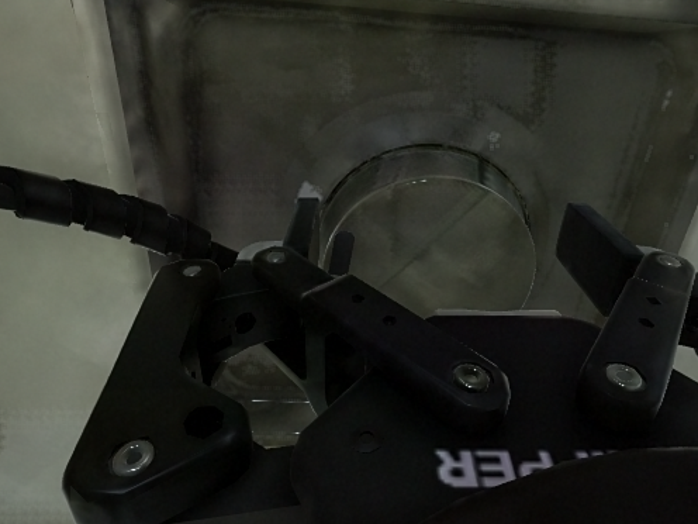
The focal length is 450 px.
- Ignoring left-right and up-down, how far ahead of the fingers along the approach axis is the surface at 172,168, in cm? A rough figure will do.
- ~2 cm.
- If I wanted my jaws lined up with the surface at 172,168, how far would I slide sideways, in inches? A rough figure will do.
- Left by 4 in.
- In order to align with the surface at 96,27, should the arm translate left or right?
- Left.
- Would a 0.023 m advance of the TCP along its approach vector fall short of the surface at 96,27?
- Nope.
